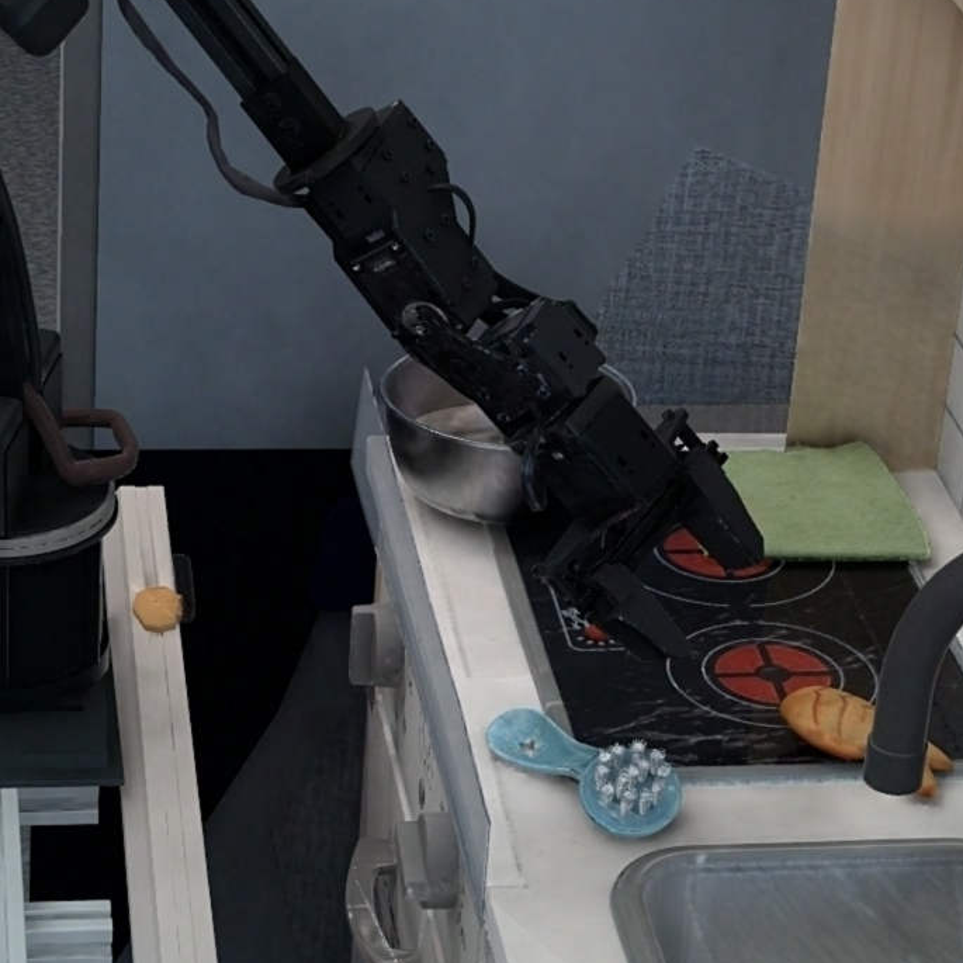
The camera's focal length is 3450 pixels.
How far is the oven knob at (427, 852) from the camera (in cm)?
144.3
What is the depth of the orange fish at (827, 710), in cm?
147.0
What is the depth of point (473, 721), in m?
1.45
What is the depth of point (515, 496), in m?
1.58
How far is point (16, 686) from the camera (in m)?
1.40
